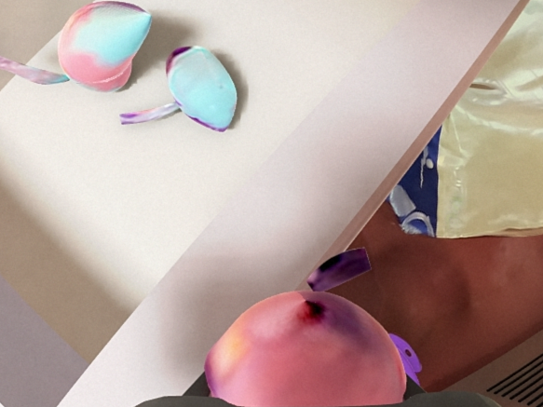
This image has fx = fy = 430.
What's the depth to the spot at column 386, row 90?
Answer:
242 millimetres
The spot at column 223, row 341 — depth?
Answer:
133 millimetres
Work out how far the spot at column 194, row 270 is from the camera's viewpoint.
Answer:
211 millimetres
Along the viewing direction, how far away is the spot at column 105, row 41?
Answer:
291 millimetres
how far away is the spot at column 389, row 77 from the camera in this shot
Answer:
244 millimetres
